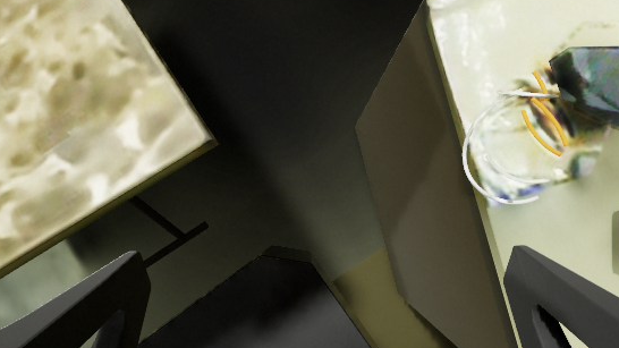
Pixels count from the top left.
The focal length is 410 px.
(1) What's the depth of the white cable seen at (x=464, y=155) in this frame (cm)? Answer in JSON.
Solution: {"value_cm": 36.1}
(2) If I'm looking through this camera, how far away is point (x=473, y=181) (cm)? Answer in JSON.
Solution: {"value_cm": 35.9}
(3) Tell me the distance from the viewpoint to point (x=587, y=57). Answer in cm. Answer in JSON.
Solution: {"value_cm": 34.0}
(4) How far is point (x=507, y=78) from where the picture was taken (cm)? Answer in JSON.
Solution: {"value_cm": 37.0}
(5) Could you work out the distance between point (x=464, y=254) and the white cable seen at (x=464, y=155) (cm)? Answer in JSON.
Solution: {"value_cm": 13.6}
